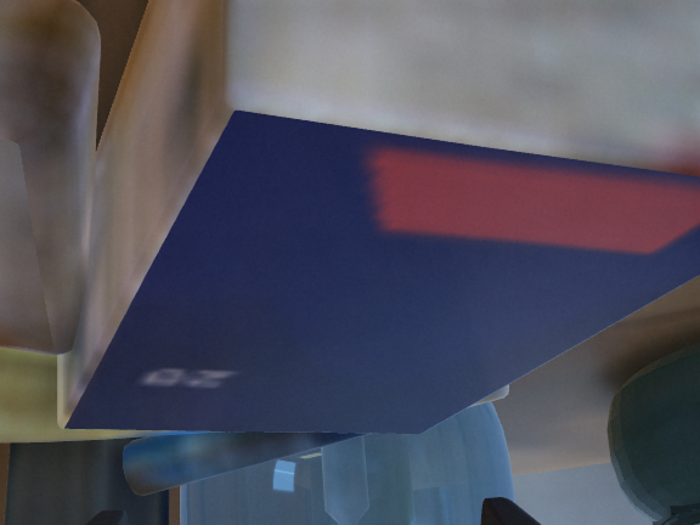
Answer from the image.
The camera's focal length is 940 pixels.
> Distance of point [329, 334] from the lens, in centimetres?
Maybe 11.3 centimetres.
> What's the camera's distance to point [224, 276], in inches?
About 3.7 inches.
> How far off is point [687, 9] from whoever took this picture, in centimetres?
Maybe 8.9 centimetres.
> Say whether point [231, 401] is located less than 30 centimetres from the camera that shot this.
Yes
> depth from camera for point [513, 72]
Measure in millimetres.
It's about 78 millimetres away.
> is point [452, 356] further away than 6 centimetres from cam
Yes
